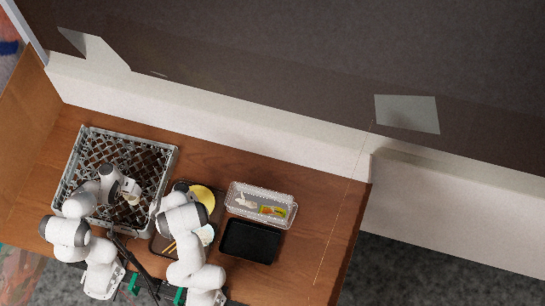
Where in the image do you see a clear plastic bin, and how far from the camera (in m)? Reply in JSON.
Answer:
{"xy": [254, 191], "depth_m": 4.479}

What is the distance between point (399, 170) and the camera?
4248 mm

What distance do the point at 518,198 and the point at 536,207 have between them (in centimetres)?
10.4

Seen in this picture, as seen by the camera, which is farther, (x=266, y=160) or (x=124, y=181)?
(x=266, y=160)

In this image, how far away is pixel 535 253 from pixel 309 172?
1.220 metres

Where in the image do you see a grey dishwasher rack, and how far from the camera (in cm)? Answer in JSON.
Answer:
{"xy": [77, 146], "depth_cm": 461.9}

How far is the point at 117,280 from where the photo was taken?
4.361m

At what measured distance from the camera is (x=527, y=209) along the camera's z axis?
13.776 feet

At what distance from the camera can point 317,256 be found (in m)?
4.378

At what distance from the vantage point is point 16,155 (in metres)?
4.467

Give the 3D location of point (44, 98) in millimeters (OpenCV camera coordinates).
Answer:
(-1120, -270, 4576)

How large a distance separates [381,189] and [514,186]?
70.6 centimetres

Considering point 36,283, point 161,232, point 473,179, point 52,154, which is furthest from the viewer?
point 36,283

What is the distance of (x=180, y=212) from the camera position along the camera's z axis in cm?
376.0

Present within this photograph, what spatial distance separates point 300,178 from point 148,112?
808 millimetres

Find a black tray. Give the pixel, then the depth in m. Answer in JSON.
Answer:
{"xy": [256, 245], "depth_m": 4.419}

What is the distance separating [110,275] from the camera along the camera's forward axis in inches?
169.07

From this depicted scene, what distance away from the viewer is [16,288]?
16.351 feet

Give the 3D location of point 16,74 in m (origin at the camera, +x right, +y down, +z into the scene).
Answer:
(-1.162, -0.358, 4.229)

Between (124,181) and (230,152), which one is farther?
(230,152)
